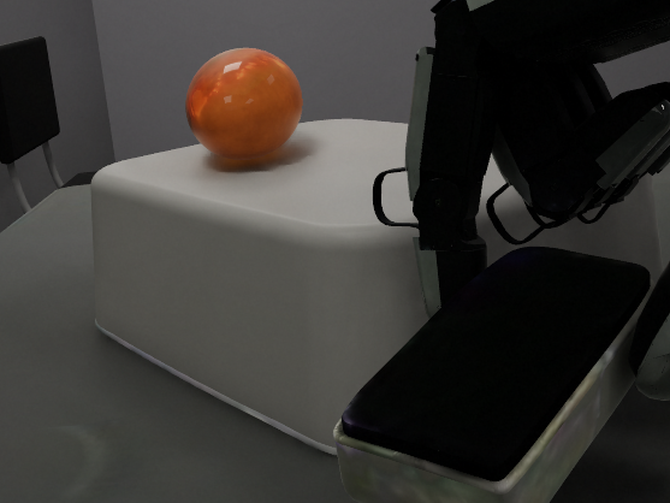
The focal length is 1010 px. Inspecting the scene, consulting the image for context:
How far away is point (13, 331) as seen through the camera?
0.579 m

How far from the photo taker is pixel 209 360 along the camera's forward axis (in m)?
0.462

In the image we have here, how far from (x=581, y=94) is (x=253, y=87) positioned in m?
0.190

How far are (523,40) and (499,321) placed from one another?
8.4 cm

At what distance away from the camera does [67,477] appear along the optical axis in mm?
399

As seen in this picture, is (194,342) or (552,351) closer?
(552,351)

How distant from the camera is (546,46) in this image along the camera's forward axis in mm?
311

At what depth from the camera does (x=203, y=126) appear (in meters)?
0.498

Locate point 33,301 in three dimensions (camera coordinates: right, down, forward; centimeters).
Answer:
(-19.2, 3.2, 63.3)

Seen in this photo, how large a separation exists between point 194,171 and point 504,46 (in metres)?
0.246

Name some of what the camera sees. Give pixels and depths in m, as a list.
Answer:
- orange mango (252, 113): 0.492 m

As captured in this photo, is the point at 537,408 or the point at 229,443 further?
the point at 229,443

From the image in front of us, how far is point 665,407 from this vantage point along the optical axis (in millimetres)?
420

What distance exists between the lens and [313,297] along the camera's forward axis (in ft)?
1.288

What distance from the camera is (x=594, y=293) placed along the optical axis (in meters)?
0.310

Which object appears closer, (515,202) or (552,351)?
(552,351)

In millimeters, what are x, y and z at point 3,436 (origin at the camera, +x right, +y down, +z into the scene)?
(-147, 82, 441)

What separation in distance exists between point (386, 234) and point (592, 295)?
9.4cm
